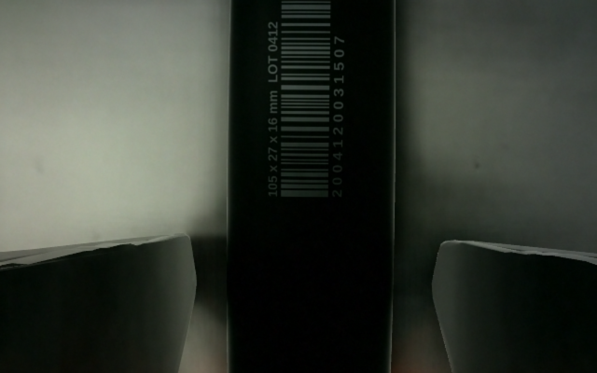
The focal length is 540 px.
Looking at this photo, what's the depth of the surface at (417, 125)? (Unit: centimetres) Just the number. 9.3
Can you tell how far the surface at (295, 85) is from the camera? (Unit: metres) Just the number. 0.076
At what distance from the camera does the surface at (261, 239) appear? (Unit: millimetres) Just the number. 79
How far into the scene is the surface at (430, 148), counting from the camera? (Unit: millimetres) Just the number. 94
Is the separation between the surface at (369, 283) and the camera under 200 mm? yes
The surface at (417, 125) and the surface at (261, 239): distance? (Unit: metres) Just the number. 0.034
